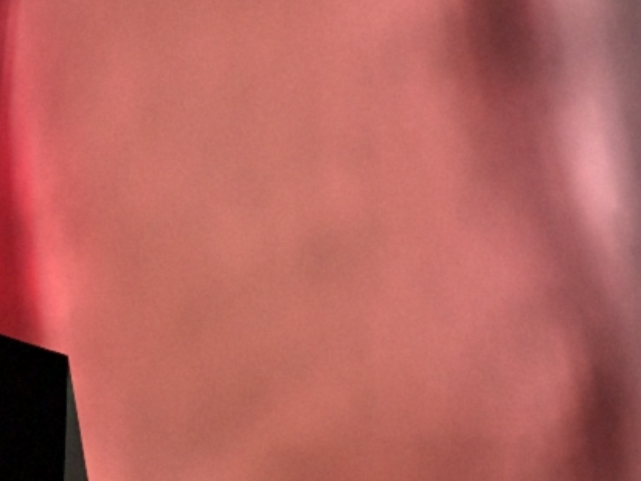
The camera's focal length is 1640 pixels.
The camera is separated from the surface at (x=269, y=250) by 12.1 cm.
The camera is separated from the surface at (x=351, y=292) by 11.8 cm.
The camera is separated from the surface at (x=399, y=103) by 11.6 cm.
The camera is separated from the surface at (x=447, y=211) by 11.5 cm.
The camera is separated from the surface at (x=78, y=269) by 13.0 cm.
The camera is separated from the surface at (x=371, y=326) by 11.7 cm.
